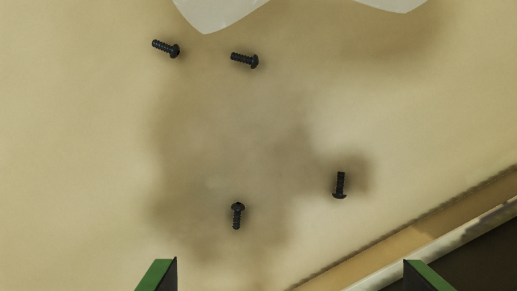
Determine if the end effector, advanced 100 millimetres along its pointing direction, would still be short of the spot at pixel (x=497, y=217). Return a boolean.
false

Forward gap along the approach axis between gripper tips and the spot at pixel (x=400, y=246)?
about 101 millimetres

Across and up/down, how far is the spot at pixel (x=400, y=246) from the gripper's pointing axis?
85 millimetres to the right / 22 millimetres down

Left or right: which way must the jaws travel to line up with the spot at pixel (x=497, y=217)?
right

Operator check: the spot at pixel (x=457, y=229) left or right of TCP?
right

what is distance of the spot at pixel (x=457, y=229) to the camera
about 245 millimetres

